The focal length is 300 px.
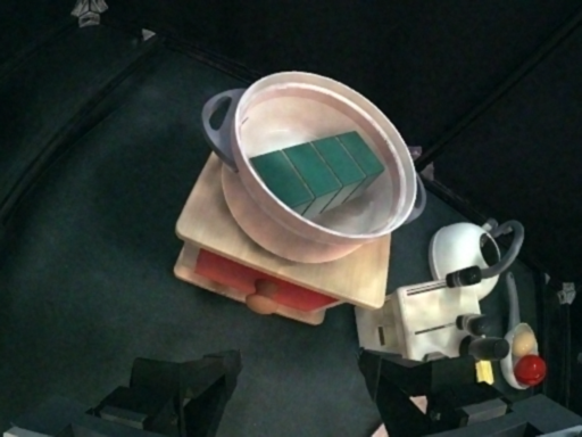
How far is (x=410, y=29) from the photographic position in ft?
0.930

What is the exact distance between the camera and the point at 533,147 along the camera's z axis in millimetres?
332

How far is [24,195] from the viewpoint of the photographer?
0.223 m

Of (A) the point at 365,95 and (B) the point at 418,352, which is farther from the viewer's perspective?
(A) the point at 365,95

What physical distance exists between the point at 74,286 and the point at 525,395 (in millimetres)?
686

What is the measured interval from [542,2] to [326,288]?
37.6 cm

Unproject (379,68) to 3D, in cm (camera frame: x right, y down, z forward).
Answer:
(11.3, -19.1, 34.2)

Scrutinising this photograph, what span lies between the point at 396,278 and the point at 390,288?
17 millimetres

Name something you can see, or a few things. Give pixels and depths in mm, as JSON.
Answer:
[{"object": "green rectangular block", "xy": [343, 176], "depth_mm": 176}, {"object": "pot", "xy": [251, 121], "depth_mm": 198}, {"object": "white kettle", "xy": [471, 239], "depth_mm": 348}]

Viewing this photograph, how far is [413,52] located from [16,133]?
0.486 metres

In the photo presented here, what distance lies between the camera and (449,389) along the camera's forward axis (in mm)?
73

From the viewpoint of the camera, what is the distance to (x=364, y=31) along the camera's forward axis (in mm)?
307

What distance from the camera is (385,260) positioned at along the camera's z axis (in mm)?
216

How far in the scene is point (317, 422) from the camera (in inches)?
9.63

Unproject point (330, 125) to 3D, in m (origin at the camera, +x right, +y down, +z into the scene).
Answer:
(0.030, -0.071, 0.223)

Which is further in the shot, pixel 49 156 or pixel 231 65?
pixel 231 65

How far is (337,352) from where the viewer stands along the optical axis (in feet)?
0.932

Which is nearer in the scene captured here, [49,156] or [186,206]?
[186,206]
